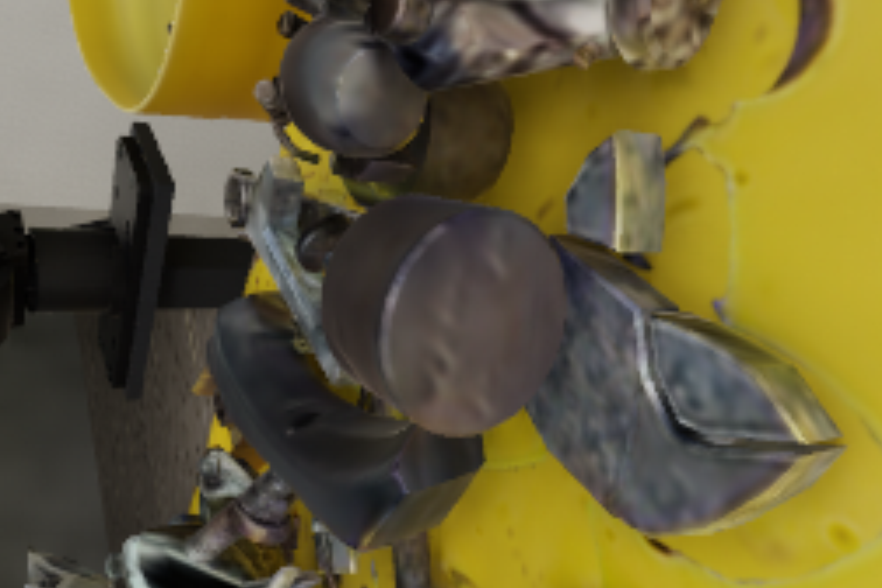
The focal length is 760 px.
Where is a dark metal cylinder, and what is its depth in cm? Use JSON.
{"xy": [407, 271], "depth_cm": 15.7}
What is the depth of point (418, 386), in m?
0.166
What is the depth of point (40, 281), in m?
0.534
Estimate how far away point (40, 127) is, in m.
0.865
